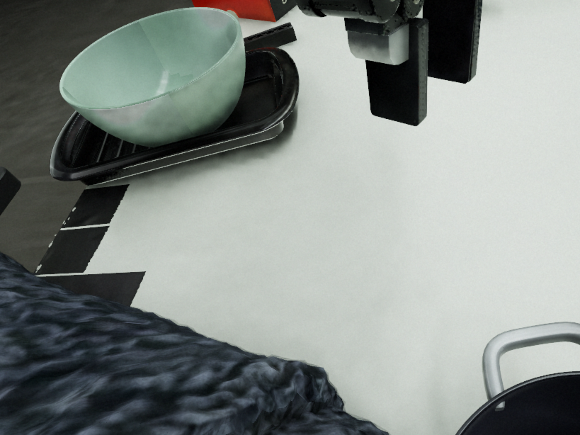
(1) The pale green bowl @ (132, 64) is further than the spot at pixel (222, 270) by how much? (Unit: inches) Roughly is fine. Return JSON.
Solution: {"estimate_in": 6}
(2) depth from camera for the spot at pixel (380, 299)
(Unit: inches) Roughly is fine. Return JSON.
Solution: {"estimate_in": 10}
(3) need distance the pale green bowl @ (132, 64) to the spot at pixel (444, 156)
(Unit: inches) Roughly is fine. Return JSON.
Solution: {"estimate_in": 13}
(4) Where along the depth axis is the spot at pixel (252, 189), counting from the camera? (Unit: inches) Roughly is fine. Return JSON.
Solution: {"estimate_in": 15}
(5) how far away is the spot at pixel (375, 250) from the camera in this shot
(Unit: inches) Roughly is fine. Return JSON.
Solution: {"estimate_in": 11}
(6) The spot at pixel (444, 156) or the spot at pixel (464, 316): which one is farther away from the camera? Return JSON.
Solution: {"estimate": "spot at pixel (444, 156)"}
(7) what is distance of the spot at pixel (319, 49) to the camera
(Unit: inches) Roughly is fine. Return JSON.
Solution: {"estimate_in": 20}
